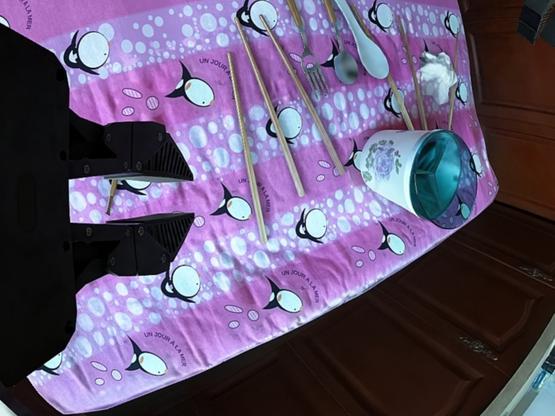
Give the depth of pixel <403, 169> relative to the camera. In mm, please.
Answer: 362 mm
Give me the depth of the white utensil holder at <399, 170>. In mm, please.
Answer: 368 mm
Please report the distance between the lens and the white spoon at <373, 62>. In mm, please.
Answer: 408 mm
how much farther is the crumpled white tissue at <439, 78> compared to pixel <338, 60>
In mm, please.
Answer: 80 mm
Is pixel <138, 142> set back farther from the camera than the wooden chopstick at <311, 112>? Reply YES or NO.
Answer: NO
